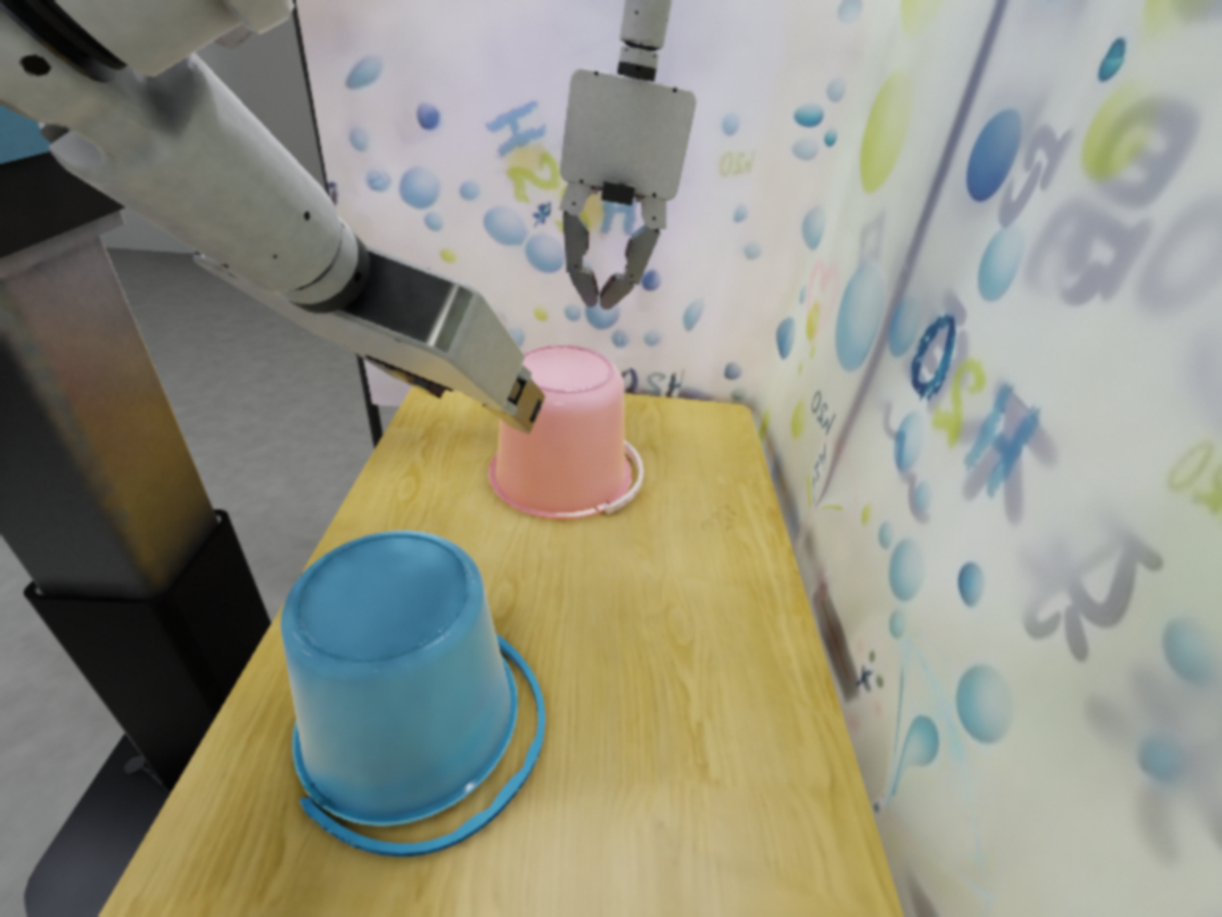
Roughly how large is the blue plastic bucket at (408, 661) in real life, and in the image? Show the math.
Real size ≈ 26.0 cm
Edge pixels: (398, 530), (430, 853)
Apparent size = √((430 - 398)² + (853 - 530)²) = 325 px
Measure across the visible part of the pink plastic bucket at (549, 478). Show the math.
Real size ≈ 23.8 cm
Edge pixels: (565, 345), (565, 518)
Apparent size = 518 - 345 = 173 px
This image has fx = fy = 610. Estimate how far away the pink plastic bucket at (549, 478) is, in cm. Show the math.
Depth = focal length · real size / apparent size = 610 · 23.8 / 173 = 83.9 cm
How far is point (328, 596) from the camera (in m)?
0.477
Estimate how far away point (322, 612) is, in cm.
46.4
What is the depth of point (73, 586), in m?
0.605
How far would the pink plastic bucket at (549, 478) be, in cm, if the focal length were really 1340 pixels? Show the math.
Depth = focal length · real size / apparent size = 1340 · 23.8 / 173 = 184.3 cm
